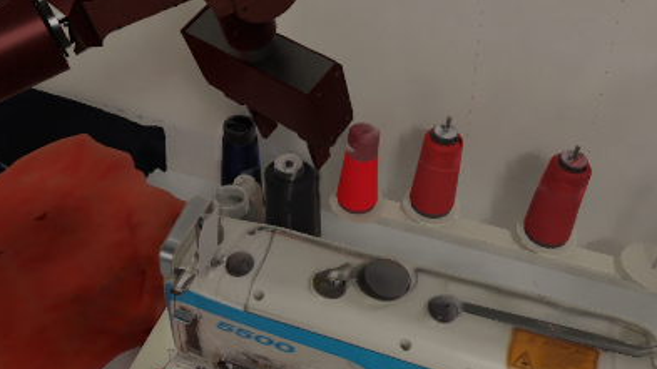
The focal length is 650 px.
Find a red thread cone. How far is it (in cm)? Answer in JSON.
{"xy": [554, 221], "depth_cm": 74.6}
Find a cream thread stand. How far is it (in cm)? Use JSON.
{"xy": [656, 278], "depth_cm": 75.7}
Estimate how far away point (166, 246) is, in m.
0.477
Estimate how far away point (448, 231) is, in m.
0.820
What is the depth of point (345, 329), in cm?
50.1
